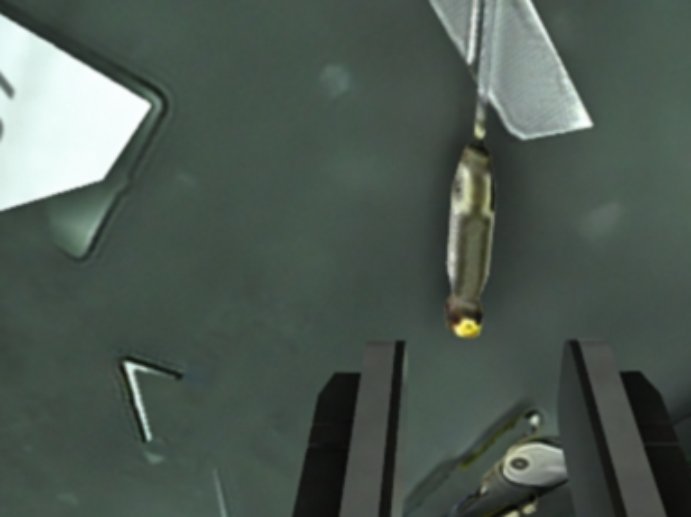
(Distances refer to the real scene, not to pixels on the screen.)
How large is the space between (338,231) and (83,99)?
63mm

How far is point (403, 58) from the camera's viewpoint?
0.146 metres

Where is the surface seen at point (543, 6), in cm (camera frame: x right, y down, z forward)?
(4.0, -5.1, 13.5)

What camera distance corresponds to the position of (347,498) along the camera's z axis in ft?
0.328

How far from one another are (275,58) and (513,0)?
0.168 feet

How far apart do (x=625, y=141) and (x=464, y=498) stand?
0.129 meters

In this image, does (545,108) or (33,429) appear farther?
(33,429)

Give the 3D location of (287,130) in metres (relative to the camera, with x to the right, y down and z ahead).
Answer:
(-0.012, -0.029, 0.160)

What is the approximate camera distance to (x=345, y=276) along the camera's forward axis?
0.182 m

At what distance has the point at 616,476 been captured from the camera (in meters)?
0.098

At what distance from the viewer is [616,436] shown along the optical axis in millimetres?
103

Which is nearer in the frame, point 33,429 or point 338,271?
point 338,271

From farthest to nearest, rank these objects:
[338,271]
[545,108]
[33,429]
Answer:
[33,429]
[338,271]
[545,108]

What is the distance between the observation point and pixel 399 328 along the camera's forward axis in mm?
191

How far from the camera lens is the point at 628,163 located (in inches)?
6.07

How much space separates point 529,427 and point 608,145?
9.3cm

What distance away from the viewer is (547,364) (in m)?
0.193
